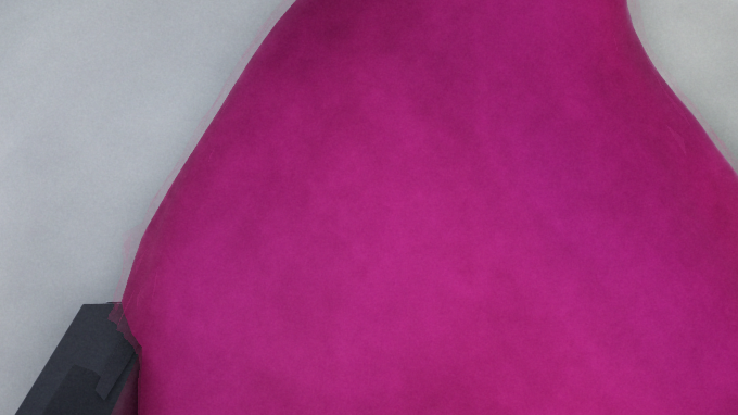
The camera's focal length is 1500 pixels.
How far does the camera sit from the spot at pixel column 79, row 359? 0.118 m
Distance from the spot at pixel column 2, row 101 to the spot at pixel column 113, row 284? 0.029 m
distance camera the spot at pixel column 2, row 101 0.143 m
How far is the spot at pixel column 218, row 14 from the spot at pixel column 147, row 116? 0.014 m
How far does the spot at pixel column 218, row 14 lie from the point of view of this shot? 0.149 m
Camera-to-spot at pixel column 147, row 116 range? 0.155 m
